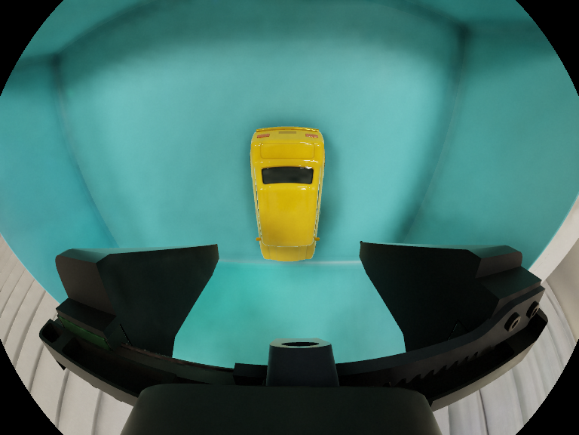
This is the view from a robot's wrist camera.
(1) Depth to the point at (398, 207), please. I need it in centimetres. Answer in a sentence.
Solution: It's roughly 16.6 centimeters from the lens.
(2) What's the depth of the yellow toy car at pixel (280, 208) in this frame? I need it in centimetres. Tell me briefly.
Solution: Roughly 11.7 centimeters from the viewpoint.
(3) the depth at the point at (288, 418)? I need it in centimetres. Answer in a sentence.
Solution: I'd say 1.4 centimeters.
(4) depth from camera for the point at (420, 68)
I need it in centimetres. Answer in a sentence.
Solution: That's 9.5 centimeters.
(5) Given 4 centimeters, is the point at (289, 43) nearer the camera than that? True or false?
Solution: false
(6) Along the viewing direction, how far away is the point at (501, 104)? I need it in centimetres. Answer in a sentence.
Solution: I'd say 6.7 centimeters.
